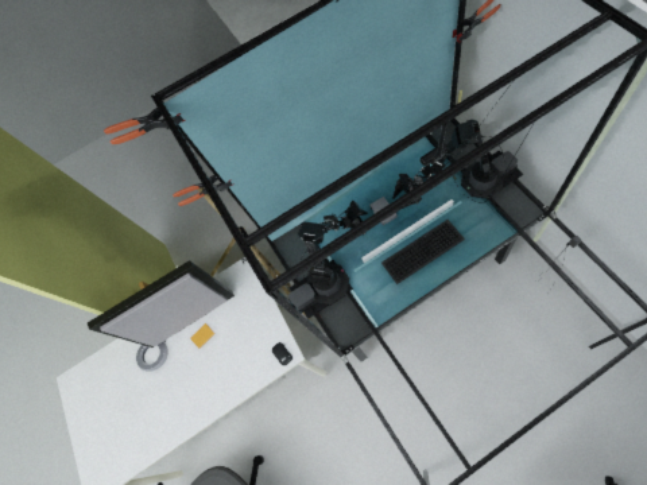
Which sits further from the lens, the grey ring at 161,363 or point 432,368?
Point 432,368 is further.
Which sits further from the lens, point 499,311 or the keyboard at 411,253?
Point 499,311 is further.
Which sits further from the lens, point 468,377 or point 126,403?
Point 468,377 is further.
Point 499,311 to the grey ring at 161,363, how far?
Looks like 1.92 m.
At what distance from the camera does point 611,468 appear?
That's 2.08 m.
For this image, determine the depth of point 165,388.
2.02 m or so.
What's the distance between the keyboard at 411,253 and point 126,403?
1.51 m or so.
what's the real distance point 609,446 to point 165,388
roughly 2.31 m
